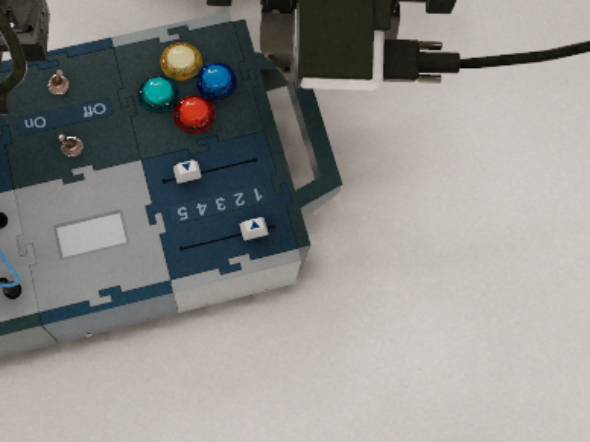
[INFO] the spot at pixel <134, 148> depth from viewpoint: 0.733 m
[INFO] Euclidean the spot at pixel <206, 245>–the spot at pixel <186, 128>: 0.096 m
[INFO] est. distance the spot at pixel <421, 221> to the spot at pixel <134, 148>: 0.256 m
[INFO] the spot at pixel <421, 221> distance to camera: 0.817 m
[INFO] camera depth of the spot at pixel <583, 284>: 0.809 m
